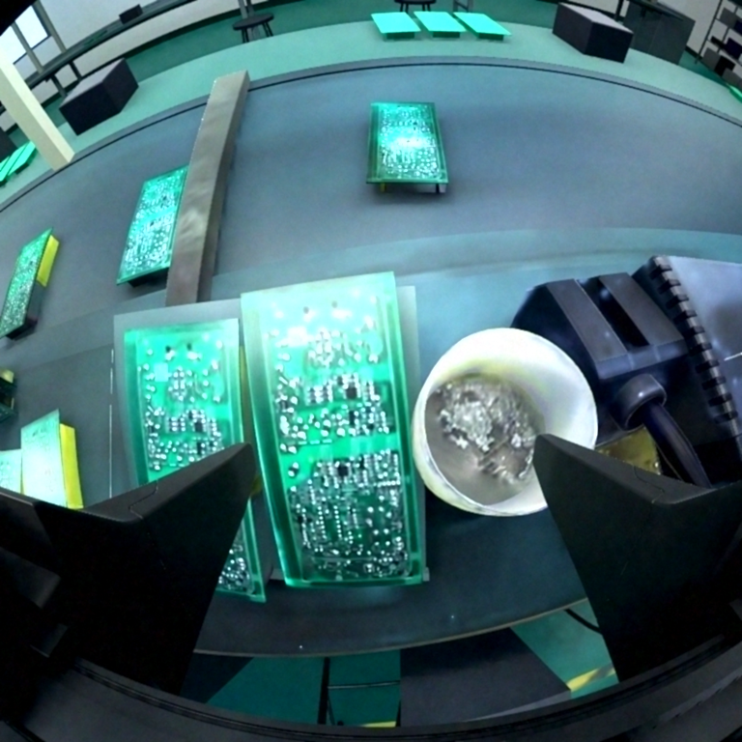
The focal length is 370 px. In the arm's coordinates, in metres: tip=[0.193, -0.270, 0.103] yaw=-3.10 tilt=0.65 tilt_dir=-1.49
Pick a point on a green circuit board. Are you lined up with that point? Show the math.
Green circuit board: at (315, 464)
Going straight down, the gripper lands at: (395, 477)
Error right in the picture ~ -0.043 m
Error up in the picture ~ 0.007 m
Picture right, in the arm's axes = (cos(yaw), sin(yaw)) = (cos(-3.10), sin(-3.10)) = (-0.999, -0.042)
Picture up, in the arm's axes = (-sin(yaw), cos(yaw)) = (0.042, -0.999)
Move = error right * picture right + error up * picture up = -0.043 * (-0.999, -0.042) + 0.007 * (0.042, -0.999) = (0.043, -0.005) m
Goal = tip + move = (0.193, -0.270) + (0.043, -0.005) = (0.236, -0.275) m
Distance to move = sqrt(0.043**2 + (-0.005)**2) = 0.043 m
Lined up (within 0.02 m)? 0.043 >= 0.02, so no
